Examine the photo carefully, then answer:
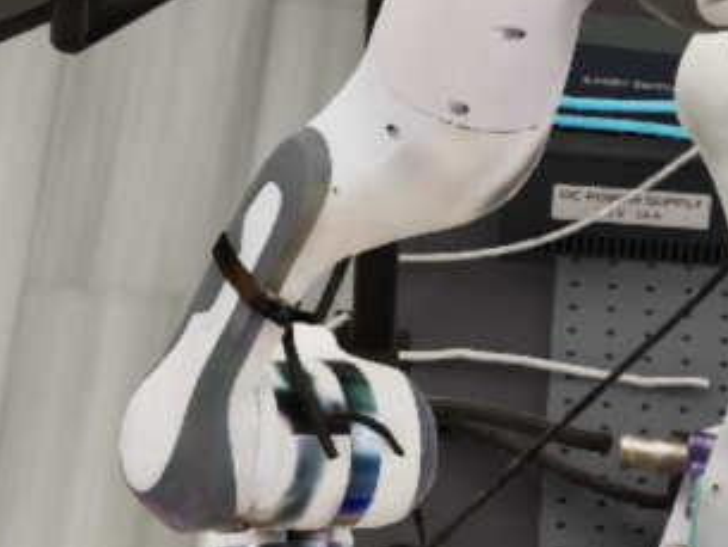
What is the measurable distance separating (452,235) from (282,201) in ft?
2.626

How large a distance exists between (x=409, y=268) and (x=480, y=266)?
0.048 m

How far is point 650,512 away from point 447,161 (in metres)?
0.636

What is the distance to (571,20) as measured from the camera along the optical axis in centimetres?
379.0

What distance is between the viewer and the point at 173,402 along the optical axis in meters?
3.897

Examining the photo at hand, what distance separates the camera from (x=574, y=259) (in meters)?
4.600

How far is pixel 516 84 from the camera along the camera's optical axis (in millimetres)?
3784

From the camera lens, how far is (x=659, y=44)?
465.0 centimetres

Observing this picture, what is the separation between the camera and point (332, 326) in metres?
4.533

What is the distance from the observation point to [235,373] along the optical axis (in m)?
3.874

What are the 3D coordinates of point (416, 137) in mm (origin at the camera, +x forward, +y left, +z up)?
(3801, -29, 74)

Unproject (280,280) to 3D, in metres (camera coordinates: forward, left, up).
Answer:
(3.845, 0.046, -0.004)

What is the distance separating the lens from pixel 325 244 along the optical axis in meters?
3.835

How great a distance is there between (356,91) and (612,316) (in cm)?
75.1

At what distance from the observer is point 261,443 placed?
3898 mm

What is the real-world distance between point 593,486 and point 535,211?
27.0 cm

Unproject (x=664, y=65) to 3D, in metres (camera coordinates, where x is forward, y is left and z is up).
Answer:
(4.600, -0.199, 0.138)
